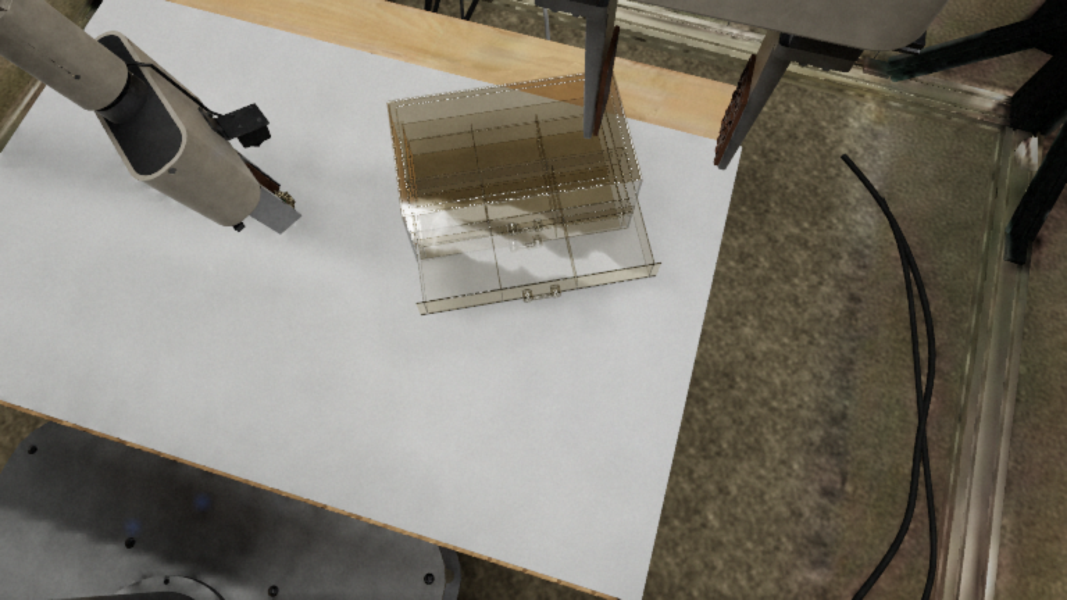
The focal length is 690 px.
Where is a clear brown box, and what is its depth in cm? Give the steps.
Location: (531, 182)
Opposite edges: (400, 209), (641, 175)
Size in pixels = √((641 − 400)² + (209 − 175)²) = 243 px
Physical size ≈ 23.1 cm
Depth = focal length × physical size ÷ size in pixels = 690 × 23.1 ÷ 243 = 65.6 cm
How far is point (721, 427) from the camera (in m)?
1.259
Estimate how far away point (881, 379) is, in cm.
129.3
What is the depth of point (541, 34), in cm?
157.9
